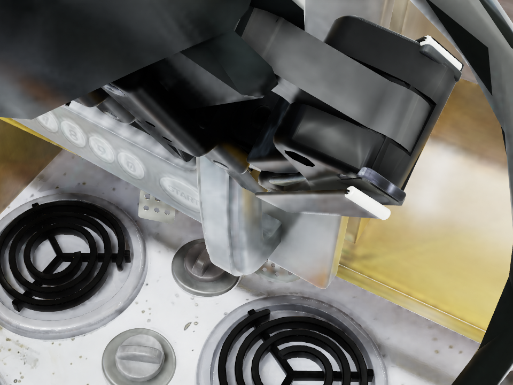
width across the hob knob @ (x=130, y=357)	1.4in
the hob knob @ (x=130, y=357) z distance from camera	21.7in
